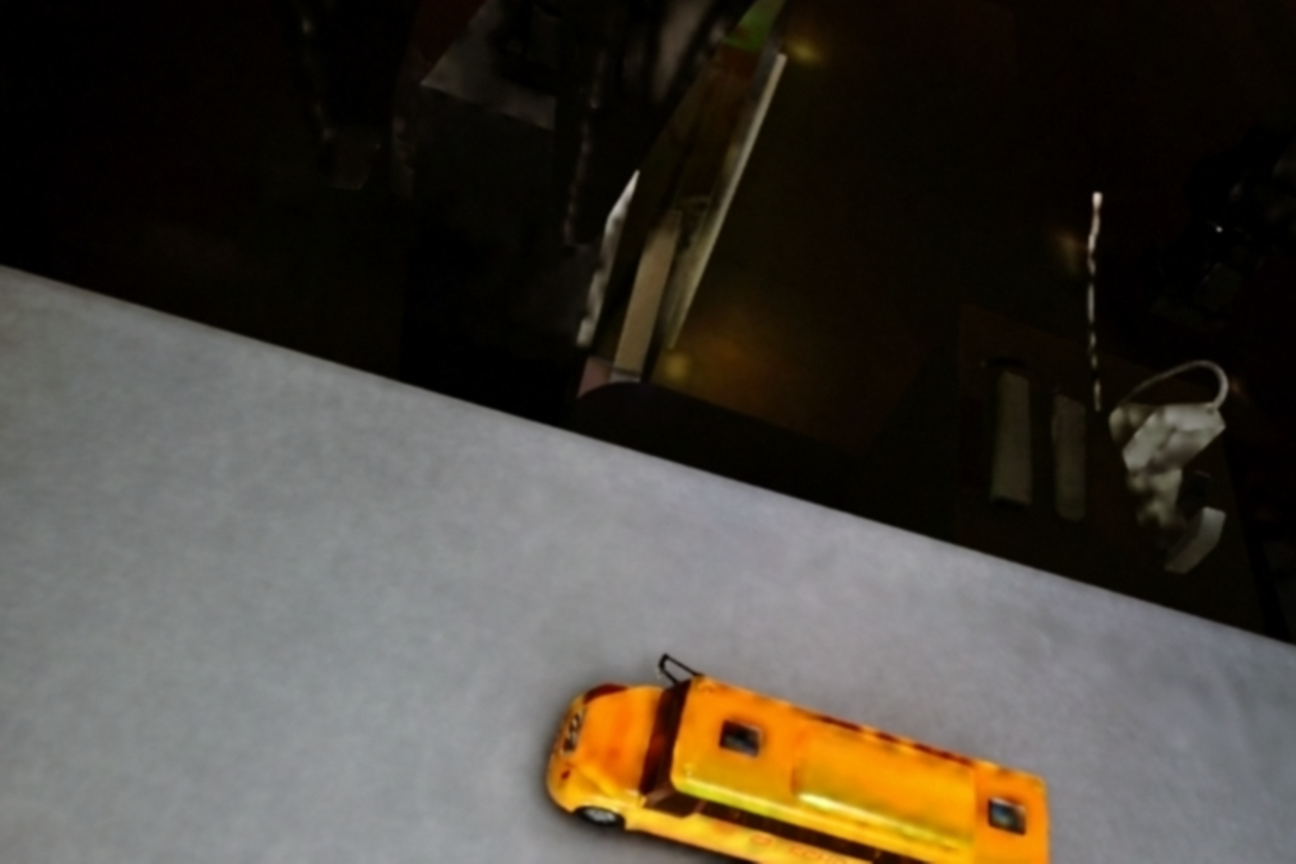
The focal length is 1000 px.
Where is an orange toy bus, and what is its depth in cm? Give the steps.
Location: (681, 758)
Edges: (562, 723), (1047, 834)
Size in the image = sqrt((1047 - 562)^2 + (834 - 723)^2) = 498 px
True size ≈ 19.3 cm
Distance from the camera = focal length * true size / size in the image = 1000 * 19.3 / 498 = 38.8 cm
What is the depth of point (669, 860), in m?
0.393
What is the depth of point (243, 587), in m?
0.410
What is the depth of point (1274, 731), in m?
0.530
